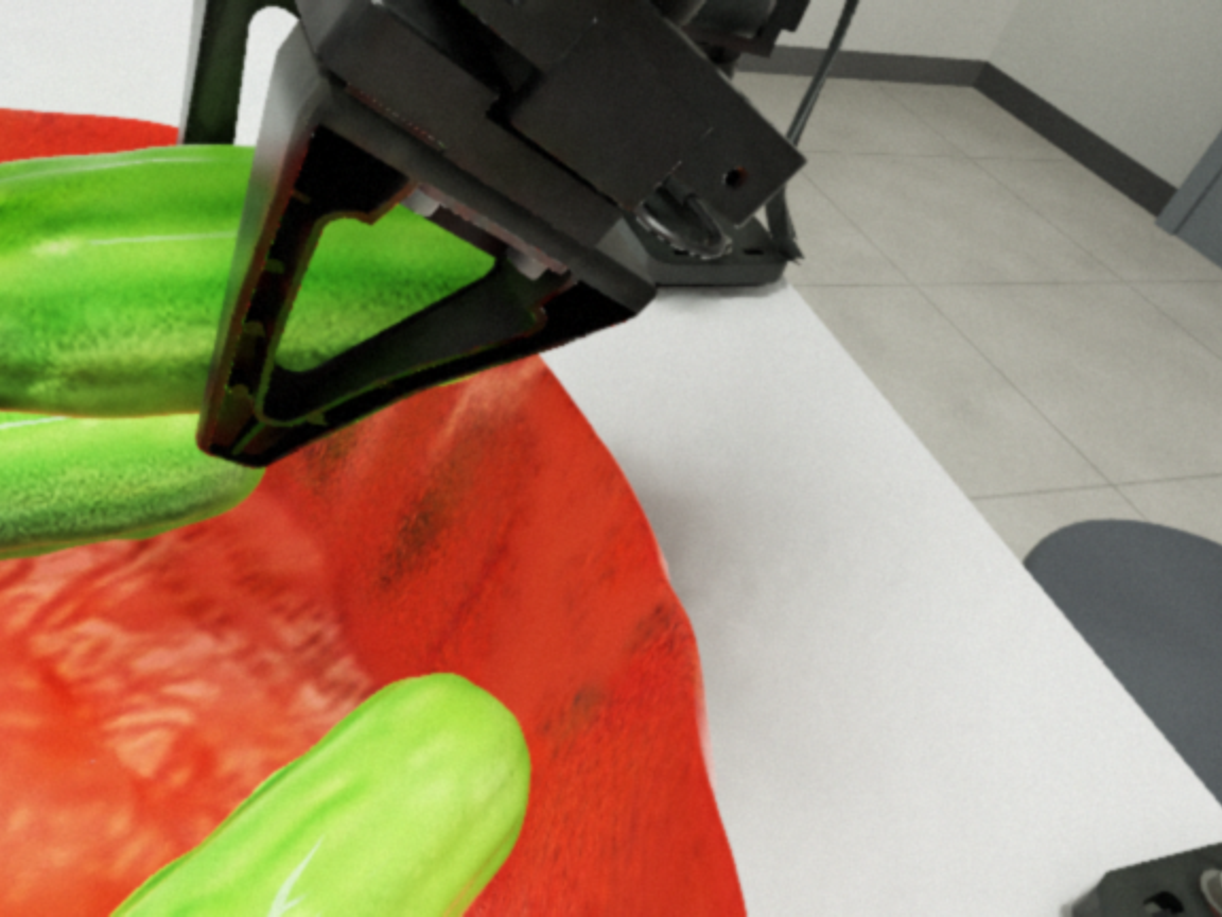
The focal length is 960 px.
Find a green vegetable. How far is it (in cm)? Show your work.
Location: (111, 291)
Edge pixels: (20, 159), (20, 413)
Apparent span = 413 − 159 = 254 px
True span ≈ 4.2 cm
Depth = focal length × true span / apparent span = 960 × 4.2 / 254 = 15.9 cm
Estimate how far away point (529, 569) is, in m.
0.234
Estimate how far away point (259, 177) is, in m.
0.128
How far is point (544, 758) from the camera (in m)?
0.209
